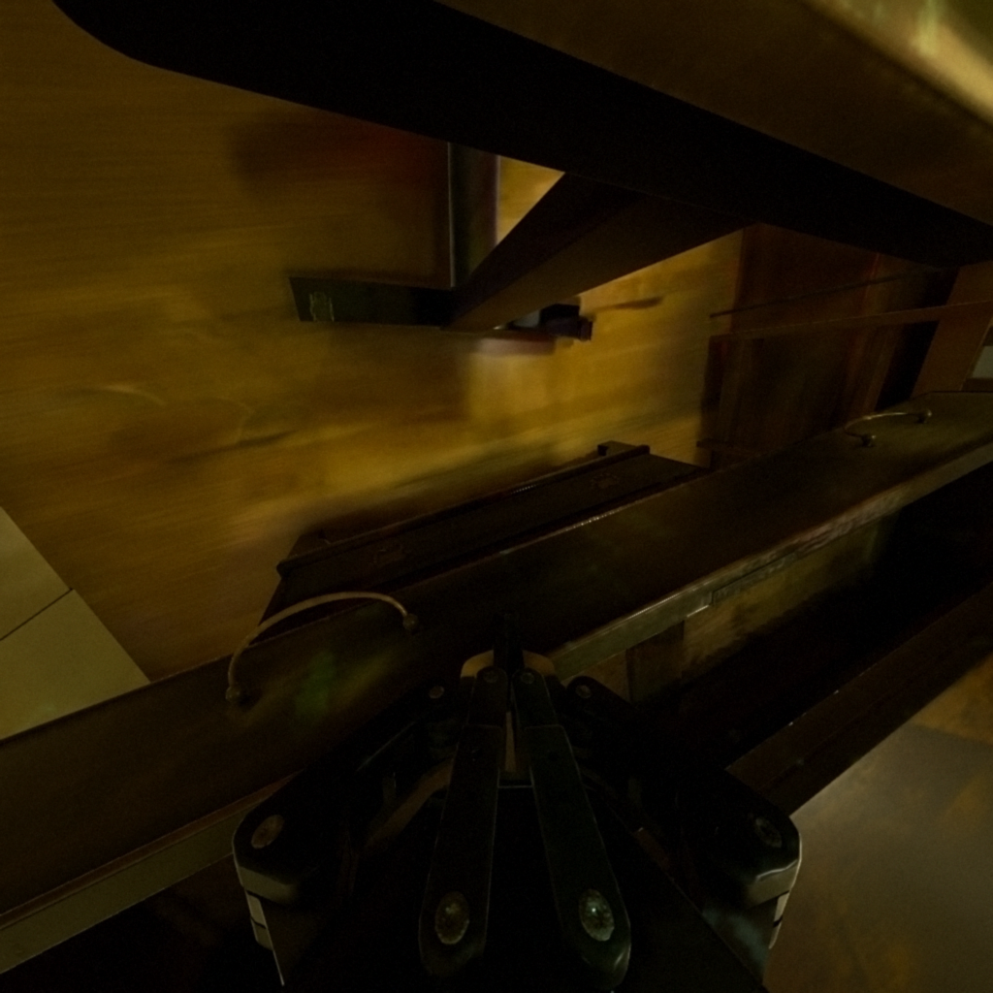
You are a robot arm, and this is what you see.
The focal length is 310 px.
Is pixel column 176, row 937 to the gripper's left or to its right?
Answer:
Left
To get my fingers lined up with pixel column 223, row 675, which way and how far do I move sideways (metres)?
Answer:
Left: 0.165 metres
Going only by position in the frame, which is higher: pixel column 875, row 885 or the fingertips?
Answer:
The fingertips
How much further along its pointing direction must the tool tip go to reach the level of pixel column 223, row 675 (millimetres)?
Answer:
Approximately 16 millimetres
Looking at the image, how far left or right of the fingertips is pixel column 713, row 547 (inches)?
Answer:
Right: 5.4 inches
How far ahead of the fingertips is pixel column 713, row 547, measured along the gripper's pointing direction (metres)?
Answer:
Approximately 0.051 metres
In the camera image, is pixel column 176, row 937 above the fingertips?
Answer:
No
